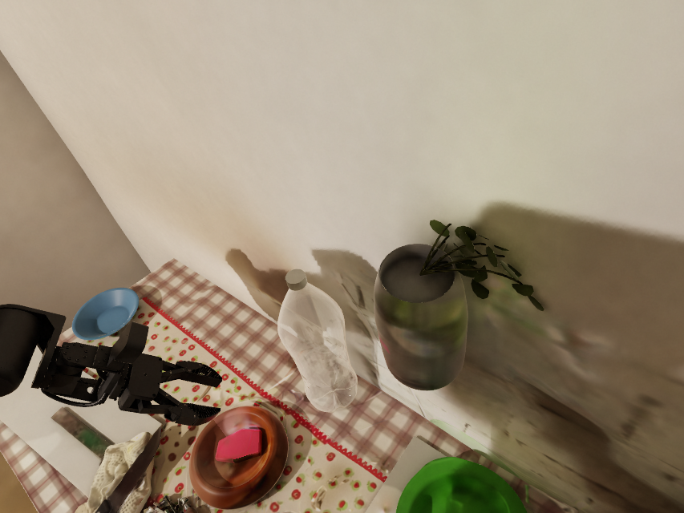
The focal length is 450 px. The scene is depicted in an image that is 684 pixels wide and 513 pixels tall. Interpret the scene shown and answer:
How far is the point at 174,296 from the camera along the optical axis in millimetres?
1196

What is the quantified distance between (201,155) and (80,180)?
821mm

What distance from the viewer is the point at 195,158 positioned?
2.554 ft

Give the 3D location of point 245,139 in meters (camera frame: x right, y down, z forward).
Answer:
(-0.134, -0.164, 0.624)

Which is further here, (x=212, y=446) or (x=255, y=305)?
(x=255, y=305)

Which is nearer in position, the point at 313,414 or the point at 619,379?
the point at 619,379

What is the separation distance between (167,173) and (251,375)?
464 millimetres

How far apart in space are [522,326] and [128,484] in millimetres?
761

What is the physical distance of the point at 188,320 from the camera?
1.13 m

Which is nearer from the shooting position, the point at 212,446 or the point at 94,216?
the point at 212,446

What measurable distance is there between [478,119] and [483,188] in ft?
0.22

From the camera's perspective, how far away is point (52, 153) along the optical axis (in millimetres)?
1274

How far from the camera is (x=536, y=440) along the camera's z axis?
0.67 metres

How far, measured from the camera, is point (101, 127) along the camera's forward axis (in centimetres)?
99.3

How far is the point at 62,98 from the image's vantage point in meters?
1.04

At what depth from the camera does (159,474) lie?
859mm

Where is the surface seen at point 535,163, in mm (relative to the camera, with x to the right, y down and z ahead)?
(155, -75, 355)
